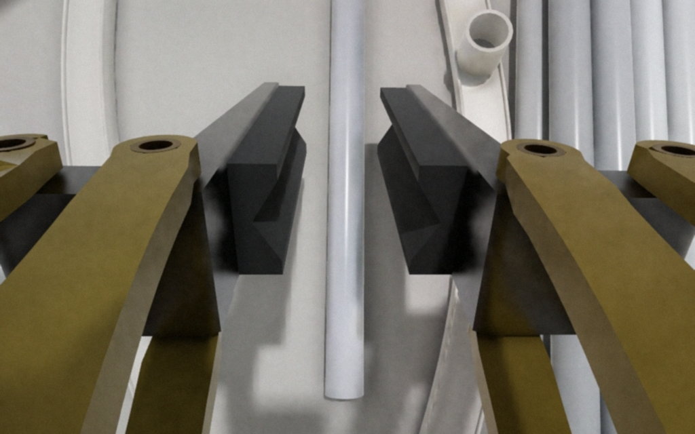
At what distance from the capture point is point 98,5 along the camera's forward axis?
6.46 inches

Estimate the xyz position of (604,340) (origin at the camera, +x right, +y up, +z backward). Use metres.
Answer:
(0.016, -0.008, -0.027)

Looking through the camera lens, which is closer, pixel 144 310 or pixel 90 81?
pixel 144 310

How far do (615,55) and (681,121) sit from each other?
31 mm

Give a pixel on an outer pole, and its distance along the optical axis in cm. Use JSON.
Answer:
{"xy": [347, 28], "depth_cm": 15.0}

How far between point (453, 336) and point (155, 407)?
3.98 inches

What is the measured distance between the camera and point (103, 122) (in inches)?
6.09

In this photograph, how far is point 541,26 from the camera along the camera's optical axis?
0.144 meters

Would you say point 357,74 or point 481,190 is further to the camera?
point 357,74

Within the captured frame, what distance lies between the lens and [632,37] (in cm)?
14.4

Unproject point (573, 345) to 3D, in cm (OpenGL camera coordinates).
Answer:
(6.0, -3.4, -11.7)

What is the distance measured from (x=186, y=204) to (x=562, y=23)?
5.24 inches

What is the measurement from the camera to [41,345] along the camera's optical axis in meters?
0.024

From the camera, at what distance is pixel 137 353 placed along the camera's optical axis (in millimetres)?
143

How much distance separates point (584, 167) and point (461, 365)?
0.321ft

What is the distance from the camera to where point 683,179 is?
49mm

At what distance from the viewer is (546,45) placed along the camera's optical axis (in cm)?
14.3
